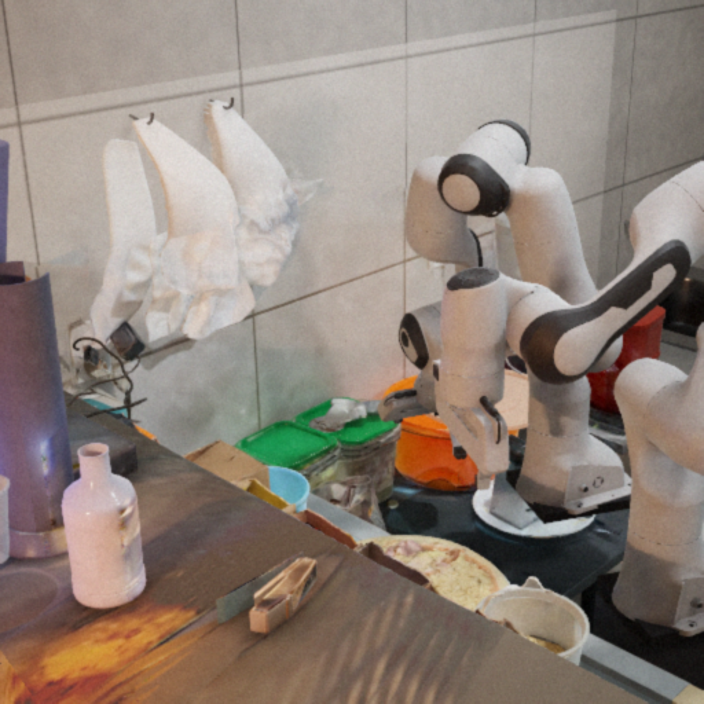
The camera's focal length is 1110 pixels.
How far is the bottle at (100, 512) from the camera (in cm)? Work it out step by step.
True span: about 18.0 cm
Edges: (93, 443), (110, 607)
Span in the image = sqrt((110 - 93)^2 + (607 - 443)^2) = 165 px
Distance = focal length * true span / span in the image = 1110 * 18.0 / 165 = 121.1 cm
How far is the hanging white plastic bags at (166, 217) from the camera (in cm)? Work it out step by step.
True span: about 37.1 cm
Edges: (161, 124), (173, 331)
Span in the image = sqrt((173 - 161)^2 + (331 - 124)^2) = 207 px
Distance = focal length * true span / span in the image = 1110 * 37.1 / 207 = 198.9 cm
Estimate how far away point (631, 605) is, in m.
1.726
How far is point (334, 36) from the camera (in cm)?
222.8
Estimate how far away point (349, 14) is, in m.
2.242
